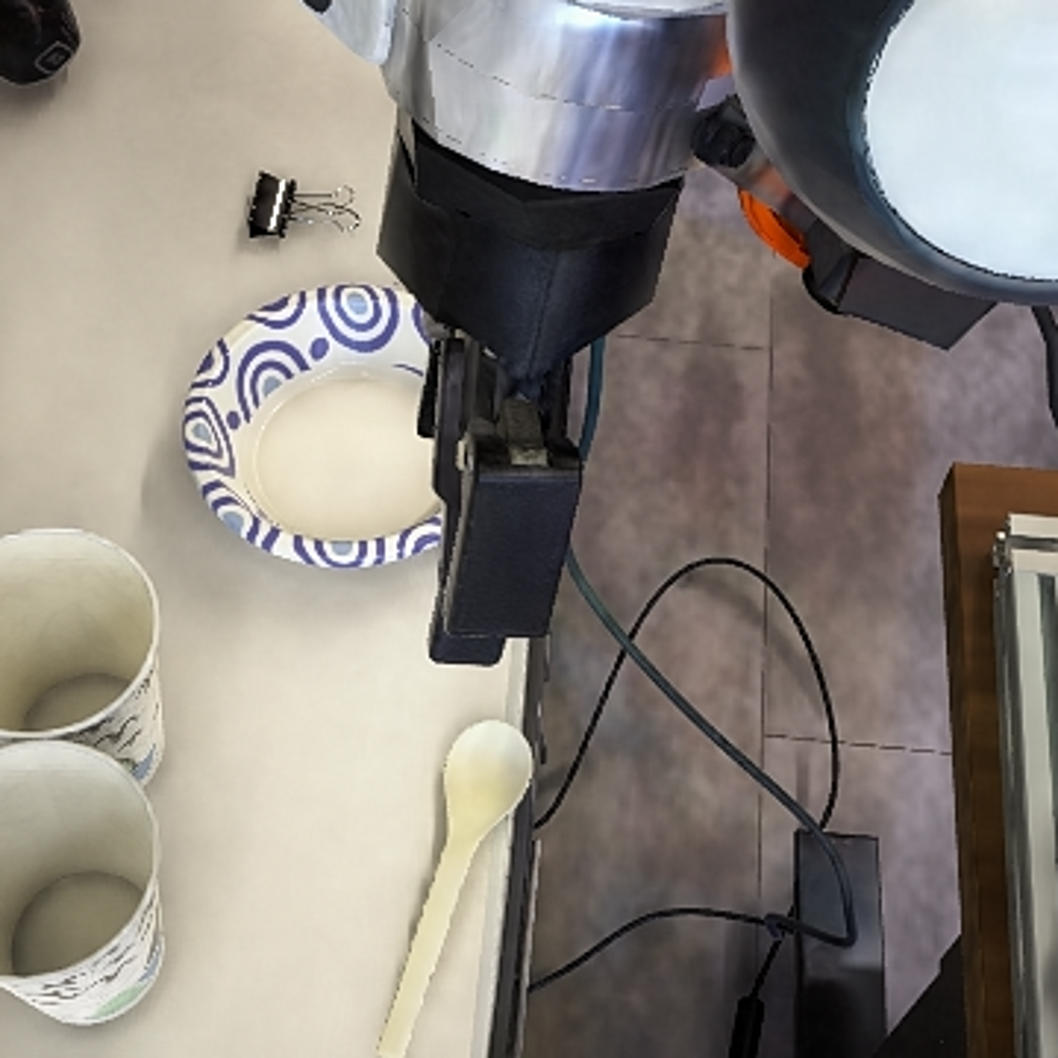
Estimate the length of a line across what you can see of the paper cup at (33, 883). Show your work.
Actual size ~ 9.6 cm
Edges: (33, 740), (33, 1004)
Size in the image = 1004 - 740 = 264 px
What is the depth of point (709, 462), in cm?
185.7
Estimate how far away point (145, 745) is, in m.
0.716
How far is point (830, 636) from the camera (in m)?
1.760
